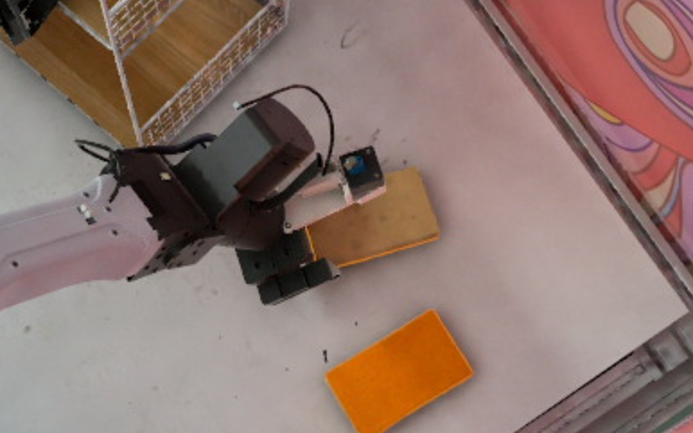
The estimated depth of the spot at (638,299) from the camera is one hundred eighteen centimetres.
The camera sees the orange cleaning sponge at pixel (383,385) at a depth of one hundred thirteen centimetres.
The spot at (42,329) has a depth from the camera of one hundred fifteen centimetres.
The distance from the spot at (205,351) to the orange cleaning sponge at pixel (383,385) is sixteen centimetres.
Between the spot at (596,44) and the spot at (444,44), the distance is fifteen centimetres.
Looking through the camera, the spot at (688,379) is about one hundred twenty-two centimetres away.
Between the spot at (670,110) and the spot at (42,329), the distance is fifty-eight centimetres.
